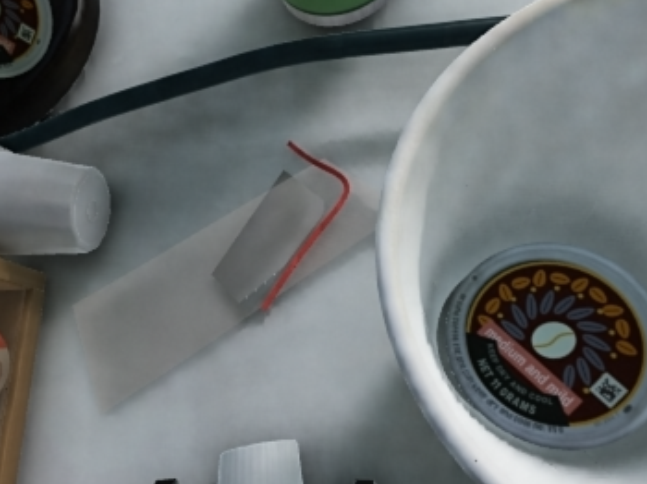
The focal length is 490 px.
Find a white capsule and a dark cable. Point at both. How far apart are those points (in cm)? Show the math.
White capsule: at (15, 213), depth ≈ 18.4 cm
Dark cable: at (187, 78), depth ≈ 18.9 cm
Offset in the image plane ≈ 8.3 cm
Depth offset = 18.9 - 18.4 = 0.5 cm
Total distance = √(offset in the image plane² + depth offset²) = √(8.3² + 0.5²) = 8.3 cm
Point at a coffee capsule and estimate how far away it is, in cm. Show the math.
Pixel: (575, 361)
Opposite edges: (486, 418), (631, 273)
Apparent size = √((631 - 486)² + (418 - 273)²) = 205 px
Actual size ≈ 5.0 cm
Depth = focal length × actual size / apparent size = 490 × 5.0 / 205 = 12.0 cm
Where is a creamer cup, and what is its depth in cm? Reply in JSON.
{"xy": [270, 468], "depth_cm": 15.1}
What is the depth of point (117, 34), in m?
0.25
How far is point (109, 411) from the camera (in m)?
0.20
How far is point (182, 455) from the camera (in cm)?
18.4
